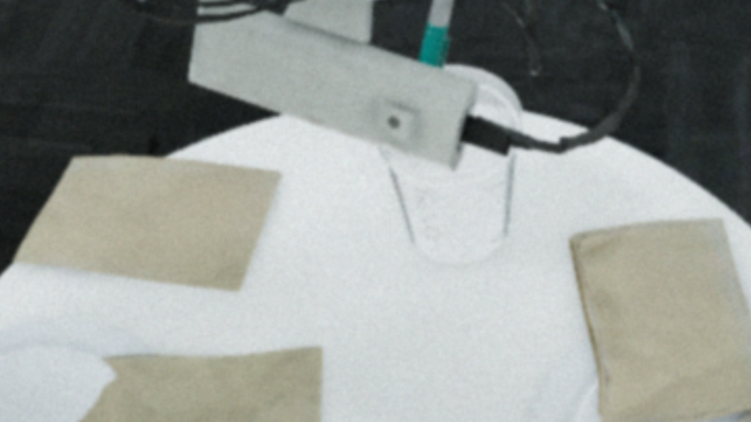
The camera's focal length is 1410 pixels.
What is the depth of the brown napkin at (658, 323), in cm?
90.2
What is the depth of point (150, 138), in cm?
200.6
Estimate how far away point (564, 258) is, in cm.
94.6
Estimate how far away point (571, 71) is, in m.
2.056
